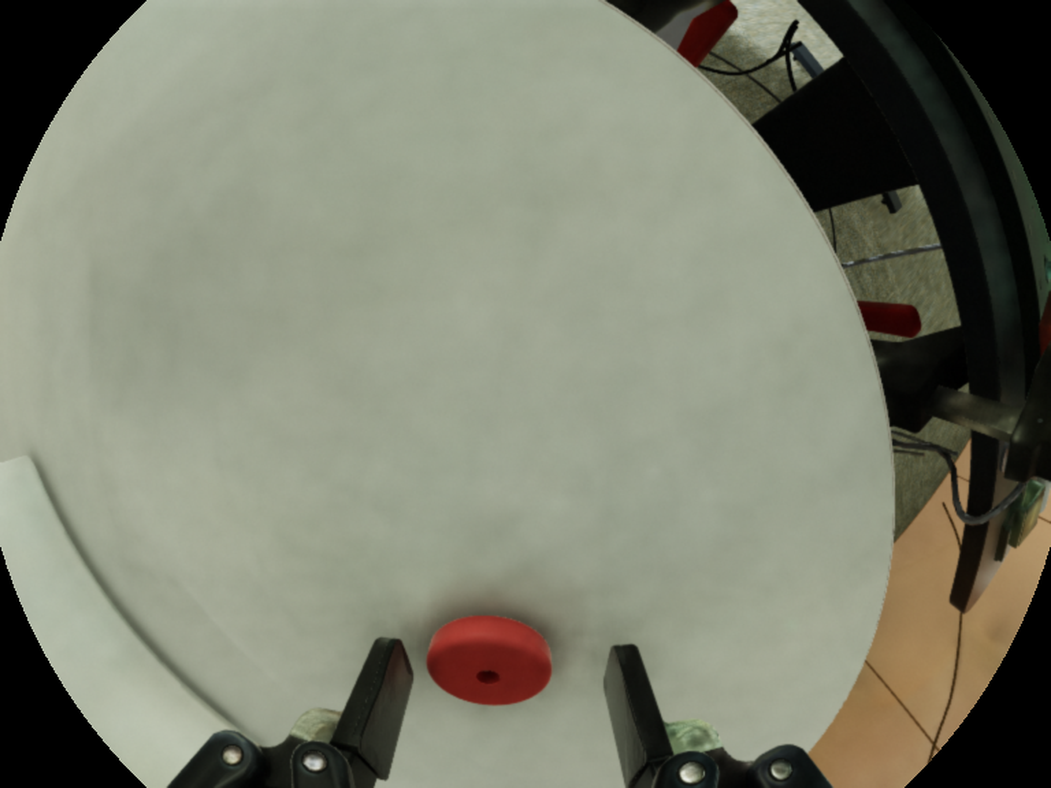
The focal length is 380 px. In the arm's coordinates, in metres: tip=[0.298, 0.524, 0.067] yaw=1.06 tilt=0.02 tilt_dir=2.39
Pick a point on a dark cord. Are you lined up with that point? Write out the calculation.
Dark cord: pixel (925, 445)
Where the gripper would land: (507, 637)
Error right in the image ≈ 0.254 m
Error up in the image ≈ 0.033 m
Image right, in the arm's axes = (cos(yaw), sin(yaw)) = (cos(1.06), sin(1.06)) = (0.489, 0.872)
Image up, in the arm's axes = (-sin(yaw), cos(yaw)) = (-0.872, 0.489)
Move = error right × image right + error up × image up = 0.254 × (0.489, 0.872) + 0.033 × (-0.872, 0.489) = (0.095, 0.238) m
New position = tip + move = (0.298, 0.524) + (0.095, 0.238) = (0.393, 0.762) m
Length of the move = √(0.095² + 0.238²) = 0.256 m
Lined up (within 0.02 m)? 0.256 ≥ 0.02, so no
